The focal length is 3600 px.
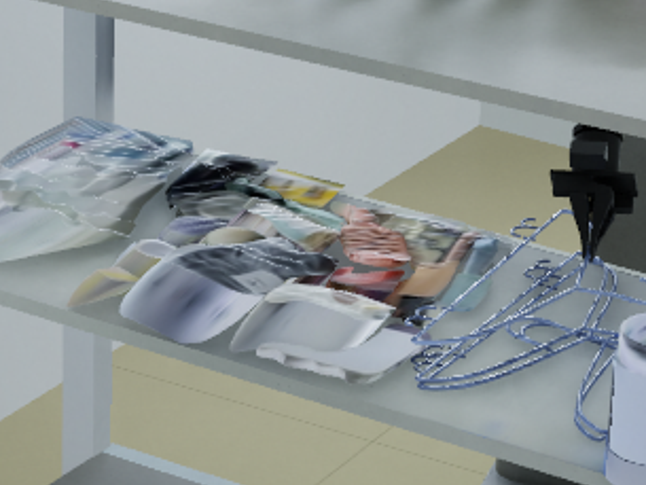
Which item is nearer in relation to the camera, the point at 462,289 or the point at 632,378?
the point at 632,378

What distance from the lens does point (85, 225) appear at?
4.389 meters

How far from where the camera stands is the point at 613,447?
388.7 centimetres

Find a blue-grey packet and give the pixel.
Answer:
[106,142]

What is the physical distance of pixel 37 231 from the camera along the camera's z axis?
4.355m

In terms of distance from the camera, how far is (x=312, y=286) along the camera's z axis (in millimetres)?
4272

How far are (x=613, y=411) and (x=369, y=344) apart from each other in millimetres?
392

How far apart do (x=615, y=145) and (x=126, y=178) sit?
2.043ft

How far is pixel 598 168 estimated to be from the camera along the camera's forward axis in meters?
4.238

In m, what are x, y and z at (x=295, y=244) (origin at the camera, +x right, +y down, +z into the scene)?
(-0.034, 0.003, 4.384)

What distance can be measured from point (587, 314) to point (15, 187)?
0.724 meters

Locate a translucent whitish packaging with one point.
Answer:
[56,206]

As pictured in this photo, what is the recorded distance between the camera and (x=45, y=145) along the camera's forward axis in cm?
456.7

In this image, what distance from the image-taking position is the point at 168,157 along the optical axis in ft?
15.072

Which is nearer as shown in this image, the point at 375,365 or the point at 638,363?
the point at 638,363

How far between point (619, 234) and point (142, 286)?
107.6 centimetres

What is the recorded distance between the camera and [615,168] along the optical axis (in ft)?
14.143

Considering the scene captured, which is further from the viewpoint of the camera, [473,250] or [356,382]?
[473,250]

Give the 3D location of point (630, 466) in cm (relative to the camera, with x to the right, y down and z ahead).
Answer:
(33.1, 24.2, 387.0)
